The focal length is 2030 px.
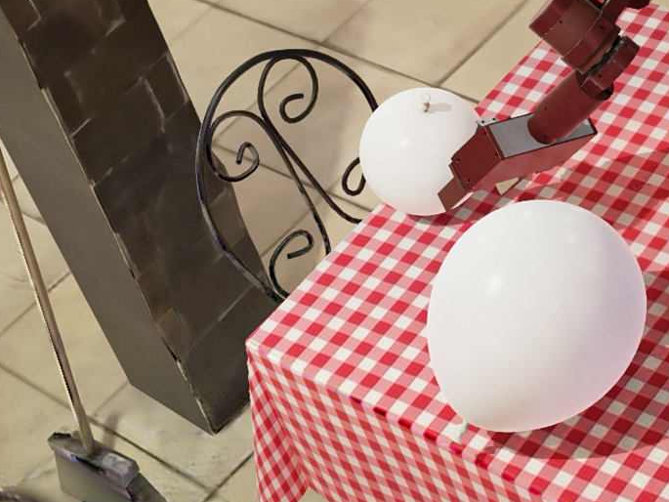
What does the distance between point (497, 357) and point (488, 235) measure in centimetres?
12.2

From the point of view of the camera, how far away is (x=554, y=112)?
2.091 m

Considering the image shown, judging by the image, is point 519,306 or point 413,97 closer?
point 519,306

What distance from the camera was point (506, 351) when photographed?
1937 mm

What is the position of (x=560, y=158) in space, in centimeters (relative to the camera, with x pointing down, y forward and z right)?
(-10.1, 220.8, 24.7)

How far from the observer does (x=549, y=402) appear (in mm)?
1963

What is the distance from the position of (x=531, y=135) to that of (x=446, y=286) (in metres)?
0.237

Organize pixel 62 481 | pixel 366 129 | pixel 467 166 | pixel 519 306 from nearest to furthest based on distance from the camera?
pixel 519 306, pixel 467 166, pixel 366 129, pixel 62 481

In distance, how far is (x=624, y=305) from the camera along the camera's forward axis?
1.956 m

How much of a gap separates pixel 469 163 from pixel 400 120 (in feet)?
0.457

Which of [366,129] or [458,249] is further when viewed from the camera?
[366,129]

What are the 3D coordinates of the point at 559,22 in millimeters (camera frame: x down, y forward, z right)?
(-226, 2002, 223)

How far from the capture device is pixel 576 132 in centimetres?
216.7

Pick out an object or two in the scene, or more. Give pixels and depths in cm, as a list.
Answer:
- large white balloon (501,365): 194.4 cm
- broom (124,484): 301.5 cm

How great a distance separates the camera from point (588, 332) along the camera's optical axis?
193.5 centimetres

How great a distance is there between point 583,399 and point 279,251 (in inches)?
29.15

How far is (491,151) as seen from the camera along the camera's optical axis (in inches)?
83.12

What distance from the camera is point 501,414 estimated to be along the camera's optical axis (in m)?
1.981
